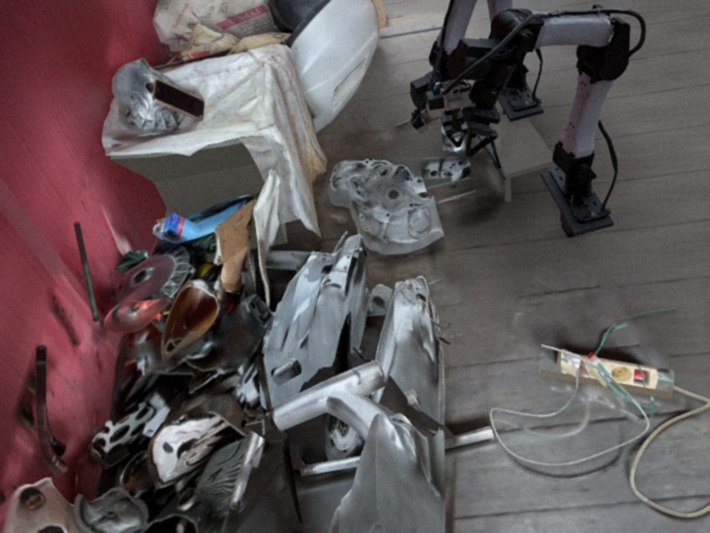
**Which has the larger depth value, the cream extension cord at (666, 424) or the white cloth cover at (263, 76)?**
white cloth cover

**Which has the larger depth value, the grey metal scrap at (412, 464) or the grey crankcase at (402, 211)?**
grey crankcase

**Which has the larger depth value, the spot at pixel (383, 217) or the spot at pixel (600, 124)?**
spot at pixel (383, 217)

